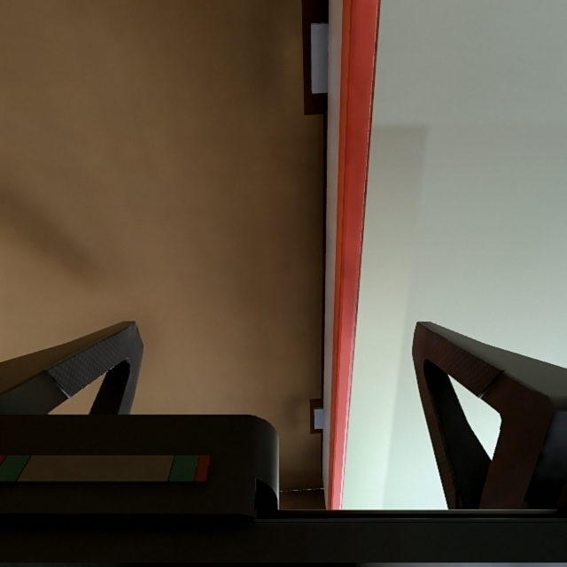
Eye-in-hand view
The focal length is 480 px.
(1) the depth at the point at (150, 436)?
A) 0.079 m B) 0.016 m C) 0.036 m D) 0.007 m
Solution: A
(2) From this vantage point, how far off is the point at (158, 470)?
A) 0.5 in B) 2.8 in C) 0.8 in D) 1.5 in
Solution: B
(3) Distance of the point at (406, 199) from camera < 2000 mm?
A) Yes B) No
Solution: A
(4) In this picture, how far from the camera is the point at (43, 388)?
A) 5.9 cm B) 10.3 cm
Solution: B
